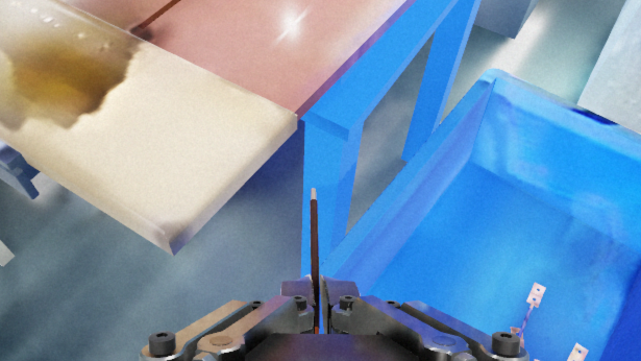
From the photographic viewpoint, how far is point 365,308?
0.148 meters

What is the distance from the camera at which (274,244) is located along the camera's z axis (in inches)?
43.27

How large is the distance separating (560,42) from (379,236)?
1237mm

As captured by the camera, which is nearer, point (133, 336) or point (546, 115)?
point (546, 115)

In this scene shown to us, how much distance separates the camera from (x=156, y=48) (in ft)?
1.016

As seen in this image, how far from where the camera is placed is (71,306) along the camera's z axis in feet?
3.273

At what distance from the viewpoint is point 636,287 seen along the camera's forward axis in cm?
63.5

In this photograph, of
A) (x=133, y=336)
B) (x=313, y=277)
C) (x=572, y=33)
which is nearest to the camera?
(x=313, y=277)

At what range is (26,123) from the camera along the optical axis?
0.271 m

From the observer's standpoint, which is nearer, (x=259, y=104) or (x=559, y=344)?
(x=259, y=104)

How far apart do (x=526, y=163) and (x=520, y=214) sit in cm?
6.8

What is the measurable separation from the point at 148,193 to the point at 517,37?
1.496 meters

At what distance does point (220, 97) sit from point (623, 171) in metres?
0.529

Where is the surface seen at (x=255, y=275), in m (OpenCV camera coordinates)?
(-0.132, 0.194, 1.055)

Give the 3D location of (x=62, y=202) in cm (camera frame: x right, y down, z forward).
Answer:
(-57.6, 5.0, 113.6)

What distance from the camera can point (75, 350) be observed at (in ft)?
3.113

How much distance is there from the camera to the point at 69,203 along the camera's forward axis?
1.135 m
